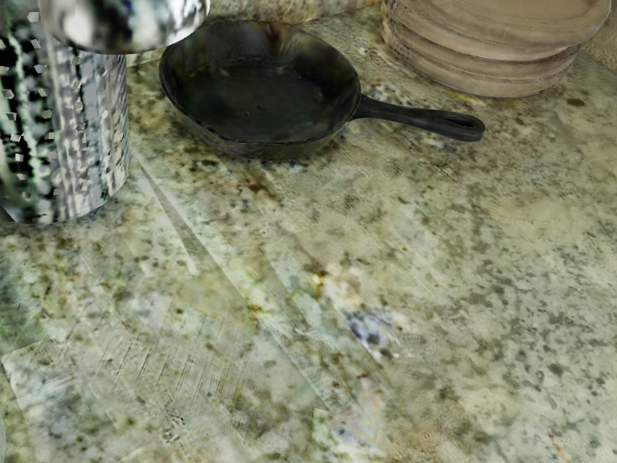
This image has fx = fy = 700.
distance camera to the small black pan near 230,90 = 574 mm
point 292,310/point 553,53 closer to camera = point 292,310
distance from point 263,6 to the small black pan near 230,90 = 104 mm
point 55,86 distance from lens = 375 mm
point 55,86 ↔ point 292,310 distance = 190 mm
